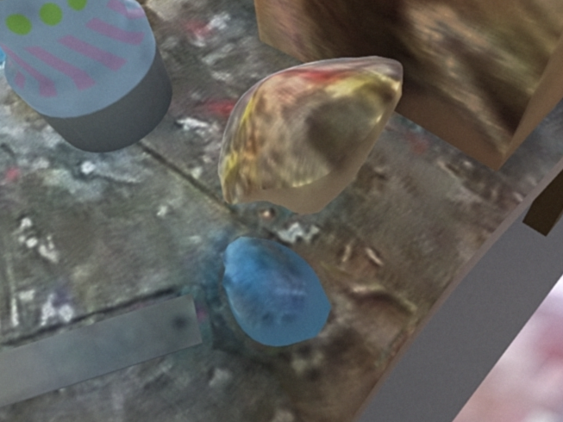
For this image, determine the depth of the grey metal ruler at (x=86, y=348).

0.262 m

Distance from camera to the pale blue container at (x=109, y=97): does it exceed 0.12 m?

yes

Tell me the distance from the camera to pixel (x=453, y=29).

0.238 m

